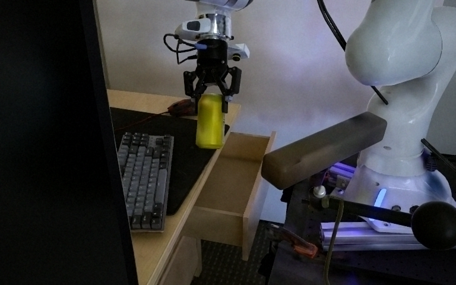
At full length, the yellow green drink can measures close to 12.8 cm.
The yellow green drink can measures 6.3 cm across.
